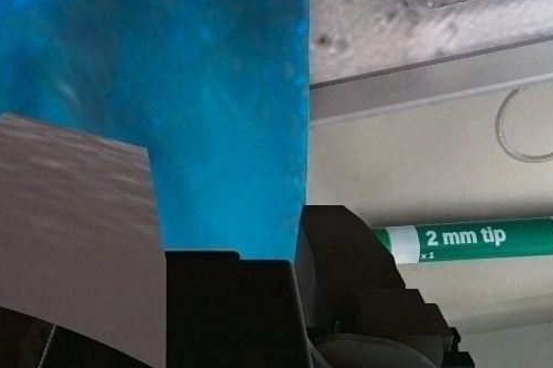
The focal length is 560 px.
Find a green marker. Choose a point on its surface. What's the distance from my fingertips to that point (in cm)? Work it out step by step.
Where the fingertips would meet: at (200, 240), depth ≈ 14.3 cm
Green marker: at (469, 238), depth ≈ 25.3 cm
Ahead = object depth - fingertip depth = 25.3 - 14.3 = 11.0 cm
Right of the fingertips ≈ 11.8 cm
Down from the fingertips ≈ 1.4 cm
Total distance = √(ahead² + right² + down²) = √(11.0² + 11.8² + 1.4²) = 16.2 cm
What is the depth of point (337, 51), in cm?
17.2
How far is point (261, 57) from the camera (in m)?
0.162
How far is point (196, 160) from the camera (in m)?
0.170
